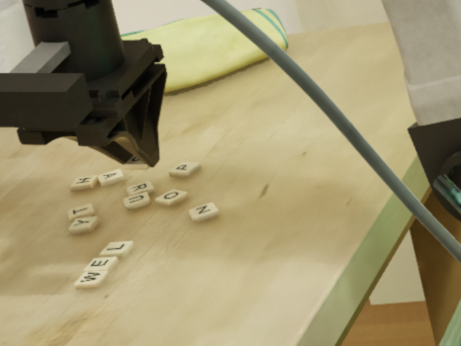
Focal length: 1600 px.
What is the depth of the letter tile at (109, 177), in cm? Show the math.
True span ≈ 1.9 cm
Endpoints: (99, 181), (122, 174)
Span in pixels = √((122 − 99)² + (181 − 174)²) = 24 px
Depth = focal length × true span ÷ span in pixels = 1600 × 1.9 ÷ 24 = 126.7 cm
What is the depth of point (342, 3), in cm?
281.3
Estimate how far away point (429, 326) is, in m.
2.91
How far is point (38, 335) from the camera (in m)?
1.03
